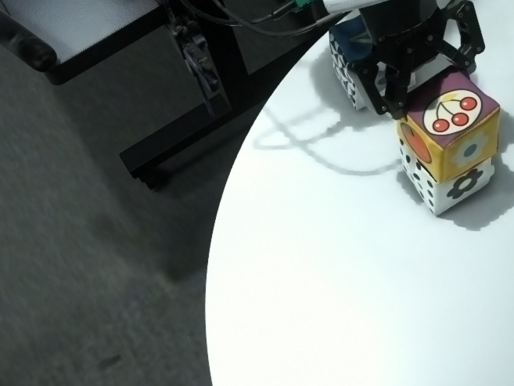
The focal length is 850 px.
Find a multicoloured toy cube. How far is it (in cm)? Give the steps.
Location: (459, 130)
Edge pixels: (413, 154), (485, 94)
Size in the image = sqrt((485 - 413)^2 + (154 - 94)^2) = 94 px
Real size: about 10.4 cm
Distance = focal length * real size / size in the image = 850 * 10.4 / 94 = 94.0 cm
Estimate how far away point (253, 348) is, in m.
0.956
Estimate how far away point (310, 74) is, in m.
1.113
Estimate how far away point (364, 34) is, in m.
1.026
